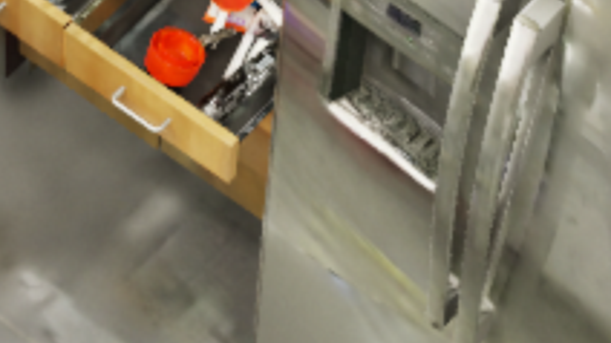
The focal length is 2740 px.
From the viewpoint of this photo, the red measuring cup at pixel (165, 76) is 435 centimeters away.
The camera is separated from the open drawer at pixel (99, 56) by 431 centimeters.
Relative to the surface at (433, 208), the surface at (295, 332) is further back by 74 centimeters.
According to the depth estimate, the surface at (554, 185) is 384 centimeters from the camera.
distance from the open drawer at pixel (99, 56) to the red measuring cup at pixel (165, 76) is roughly 11 centimeters
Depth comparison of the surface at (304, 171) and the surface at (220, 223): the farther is the surface at (220, 223).
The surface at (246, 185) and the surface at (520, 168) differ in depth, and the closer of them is the surface at (520, 168).
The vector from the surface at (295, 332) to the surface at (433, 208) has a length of 80 centimeters.
